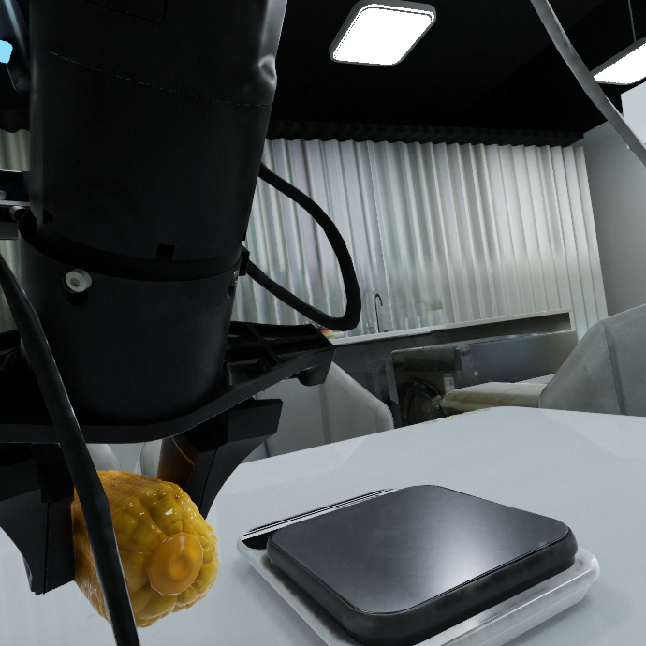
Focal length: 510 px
Query: camera to the surface at (28, 55) distance pls
Answer in mm. Tell me briefly.
Result: Maybe 117 millimetres.
Query: Tell me the depth offset from the surface at (203, 133) to the surface at (11, 358). Answer in mm. Answer in a sentence.
Result: The surface at (11, 358) is farther by 47 millimetres.
Query: If I drew a straight line from the surface at (194, 339) to the surface at (28, 55), how long would it be (mm)? Tell me briefly.
Result: 76 millimetres or so.
Query: What's the distance between the surface at (533, 538) and the surface at (265, 576) (mm)? Tell me briefly.
Result: 154 millimetres or so.
Query: What distance is there between the surface at (101, 422) and the surface at (203, 133) (mm)? Tell me briefly.
Result: Somewhere around 83 millimetres.
Query: what is distance of the surface at (265, 576) to the camera
Answer in mm. Answer in a sentence.
Result: The depth is 299 millimetres.
Query: quick check: the surface at (101, 422) or the surface at (533, 538) closer to cam? Tell me briefly.
Result: Looks like the surface at (101, 422).
Query: What depth would a depth sensor at the camera report for the surface at (194, 339) (mm)? Tell me briefly.
Result: 144 millimetres from the camera.
